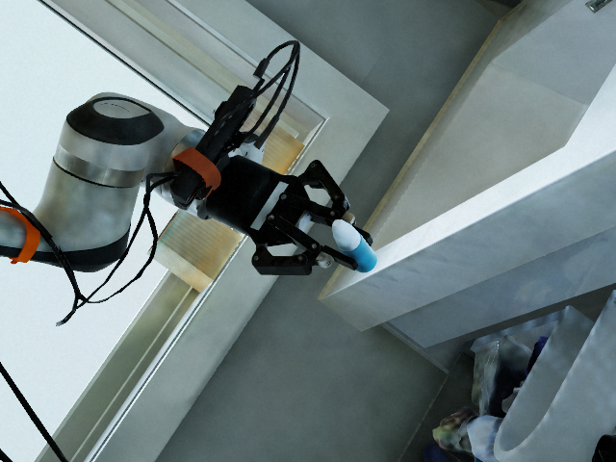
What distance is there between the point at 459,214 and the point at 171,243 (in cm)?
47.7

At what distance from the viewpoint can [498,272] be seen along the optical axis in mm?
1539

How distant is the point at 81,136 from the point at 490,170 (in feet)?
1.967

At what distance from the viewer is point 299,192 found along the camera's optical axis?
5.098ft

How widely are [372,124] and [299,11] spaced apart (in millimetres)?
185

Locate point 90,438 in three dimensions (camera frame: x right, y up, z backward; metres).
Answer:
(-0.275, -0.263, -1.875)

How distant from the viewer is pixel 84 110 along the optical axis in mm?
1523

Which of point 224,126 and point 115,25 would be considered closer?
point 224,126

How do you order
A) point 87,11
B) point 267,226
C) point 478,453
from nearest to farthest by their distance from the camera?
point 267,226
point 478,453
point 87,11

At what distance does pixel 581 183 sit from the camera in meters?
1.281

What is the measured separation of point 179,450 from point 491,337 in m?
0.416

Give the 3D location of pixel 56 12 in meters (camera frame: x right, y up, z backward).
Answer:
(-0.342, 0.298, -2.014)

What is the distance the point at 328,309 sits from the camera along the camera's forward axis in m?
1.941

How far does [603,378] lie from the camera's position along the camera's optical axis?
154.3 cm

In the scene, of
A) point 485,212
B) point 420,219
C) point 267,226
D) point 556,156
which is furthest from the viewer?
point 420,219

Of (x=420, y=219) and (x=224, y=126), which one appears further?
(x=420, y=219)

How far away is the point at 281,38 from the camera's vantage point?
198.4cm

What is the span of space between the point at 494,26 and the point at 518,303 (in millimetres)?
589

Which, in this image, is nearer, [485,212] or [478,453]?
[485,212]

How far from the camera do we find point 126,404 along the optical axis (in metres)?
1.854

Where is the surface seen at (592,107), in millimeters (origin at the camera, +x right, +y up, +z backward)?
(259, 113, -1351)

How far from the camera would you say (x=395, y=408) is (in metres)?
1.941

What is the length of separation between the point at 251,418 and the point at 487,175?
43.0 centimetres
